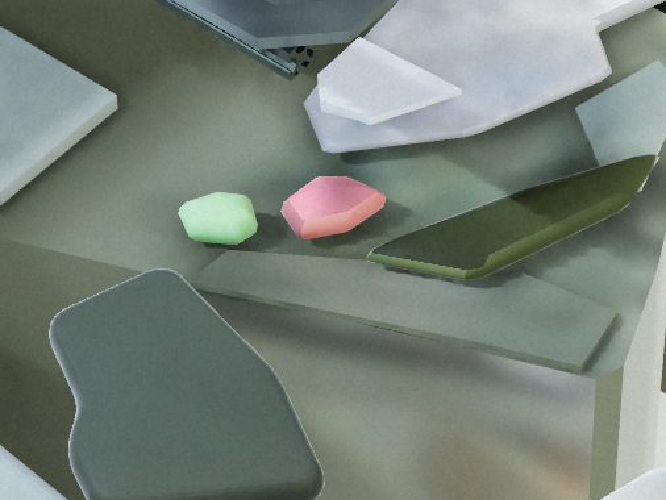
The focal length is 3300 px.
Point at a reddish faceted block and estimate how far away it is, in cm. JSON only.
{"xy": [341, 196], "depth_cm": 185.5}
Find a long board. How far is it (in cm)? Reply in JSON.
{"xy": [554, 326], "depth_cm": 182.2}
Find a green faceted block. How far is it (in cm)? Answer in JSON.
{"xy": [216, 209], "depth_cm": 184.9}
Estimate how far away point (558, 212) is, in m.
1.849
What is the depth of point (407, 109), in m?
1.908
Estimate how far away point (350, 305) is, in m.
1.833
